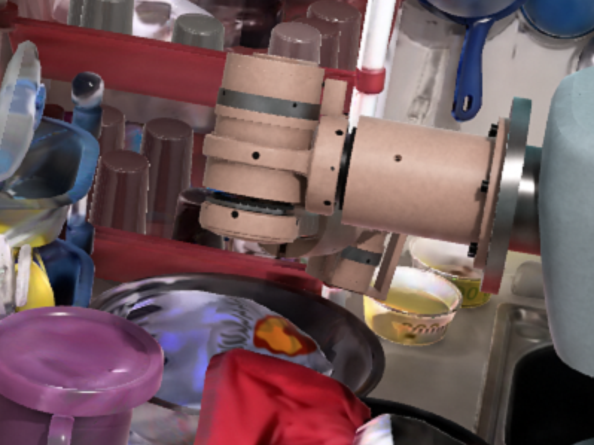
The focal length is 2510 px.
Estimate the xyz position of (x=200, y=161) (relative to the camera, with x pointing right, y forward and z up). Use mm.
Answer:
(-112, 2907, 71)

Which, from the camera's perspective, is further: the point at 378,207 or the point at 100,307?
the point at 100,307

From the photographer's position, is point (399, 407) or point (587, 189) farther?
point (399, 407)

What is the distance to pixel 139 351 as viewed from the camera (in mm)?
2312

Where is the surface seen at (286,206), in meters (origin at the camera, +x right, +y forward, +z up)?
(-0.009, 2.113, 0.014)

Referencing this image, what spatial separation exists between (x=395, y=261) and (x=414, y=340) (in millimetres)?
331

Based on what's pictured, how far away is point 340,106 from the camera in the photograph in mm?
2117

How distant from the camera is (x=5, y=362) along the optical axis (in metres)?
2.269

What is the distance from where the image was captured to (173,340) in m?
2.547

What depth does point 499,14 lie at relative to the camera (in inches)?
109.15

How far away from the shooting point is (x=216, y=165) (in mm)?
2102

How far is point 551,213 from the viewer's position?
80.30 inches

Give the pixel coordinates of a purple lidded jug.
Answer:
(20, 346)

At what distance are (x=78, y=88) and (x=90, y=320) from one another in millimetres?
255

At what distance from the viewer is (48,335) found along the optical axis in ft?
7.593

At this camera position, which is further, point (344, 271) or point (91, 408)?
point (344, 271)

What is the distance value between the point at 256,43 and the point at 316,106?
2.180 feet

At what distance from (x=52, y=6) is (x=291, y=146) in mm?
743
